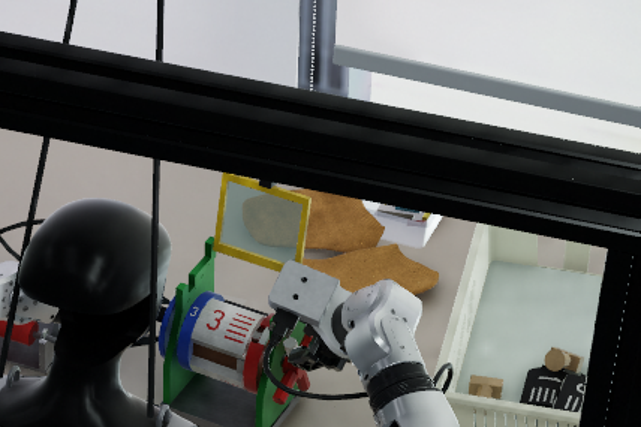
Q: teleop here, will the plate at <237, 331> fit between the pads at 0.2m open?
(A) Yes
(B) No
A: A
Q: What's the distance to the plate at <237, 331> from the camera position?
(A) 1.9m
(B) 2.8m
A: B
